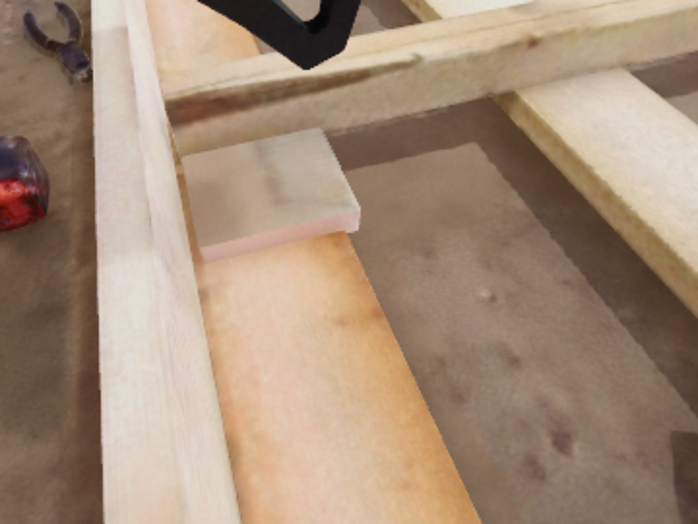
The Euclidean distance from the pale wooden block near (x=276, y=185) to the pliers near (x=80, y=61) measures 28.4 cm.
Point (x=633, y=123) appears at a camera distance of 30.9 cm.
Point (x=309, y=63) lies at roughly 13.8 cm from the camera.
